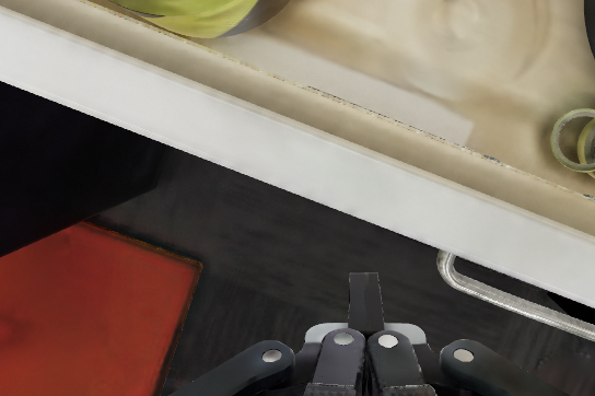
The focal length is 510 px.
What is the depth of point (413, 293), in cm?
99.9
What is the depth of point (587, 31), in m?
0.252
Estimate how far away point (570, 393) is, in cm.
101.5
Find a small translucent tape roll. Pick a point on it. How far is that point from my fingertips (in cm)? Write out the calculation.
Where the fingertips would meet: at (364, 298), depth ≈ 18.0 cm
Small translucent tape roll: at (592, 169), depth ≈ 24.4 cm
Forward = object depth - fingertip depth = 24.4 - 18.0 = 6.4 cm
Right of the fingertips ≈ 11.0 cm
Down from the fingertips ≈ -4.2 cm
Total distance = √(forward² + right² + down²) = √(6.4² + 11.0² + (-4.2)²) = 13.4 cm
